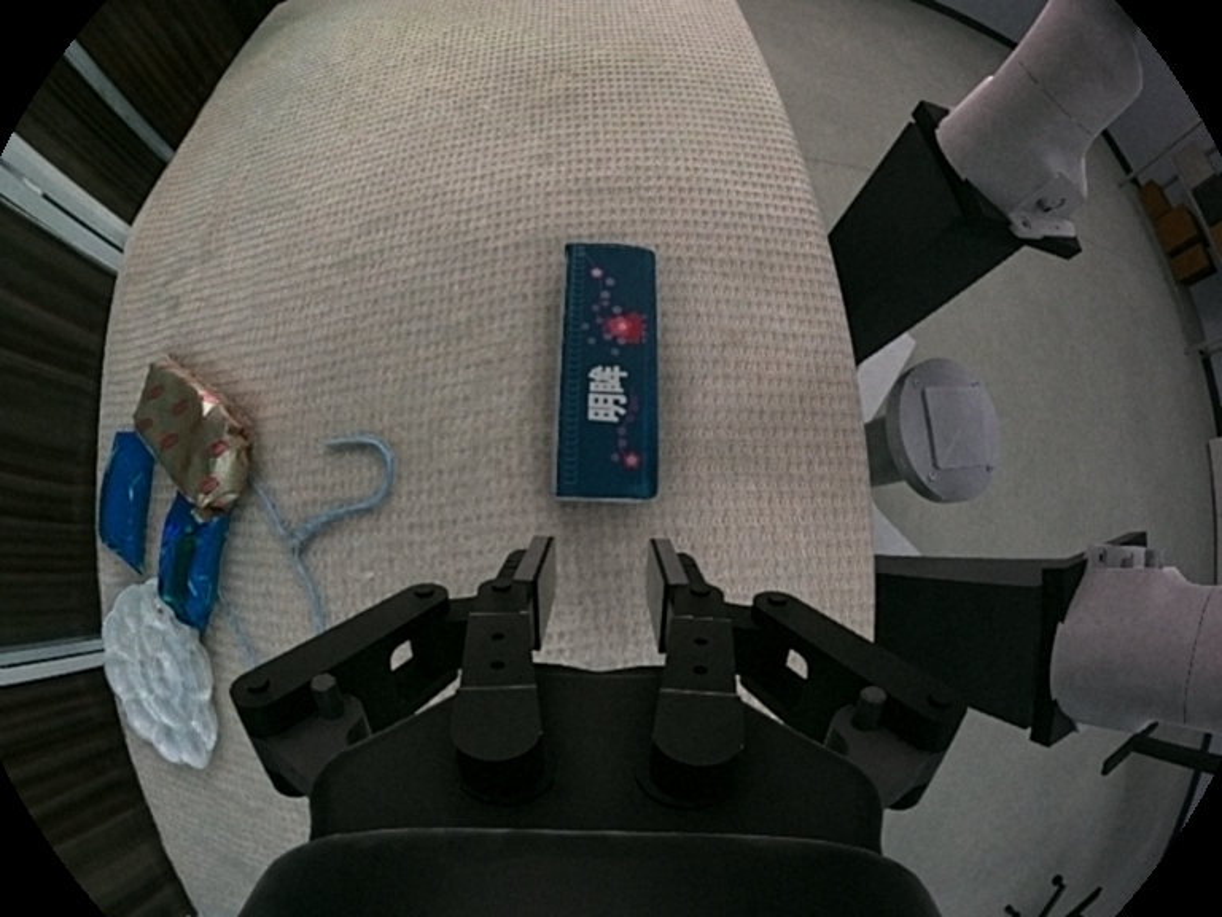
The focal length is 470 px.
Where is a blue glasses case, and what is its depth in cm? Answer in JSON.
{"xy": [613, 374], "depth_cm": 25.7}
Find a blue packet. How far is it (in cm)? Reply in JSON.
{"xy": [194, 565], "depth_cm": 24.3}
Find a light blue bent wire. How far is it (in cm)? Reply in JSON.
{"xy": [334, 441], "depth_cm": 28.0}
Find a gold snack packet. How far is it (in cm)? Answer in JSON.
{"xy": [171, 419], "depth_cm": 24.6}
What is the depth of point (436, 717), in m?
0.064
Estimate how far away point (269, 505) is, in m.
0.271
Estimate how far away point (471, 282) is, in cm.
30.5
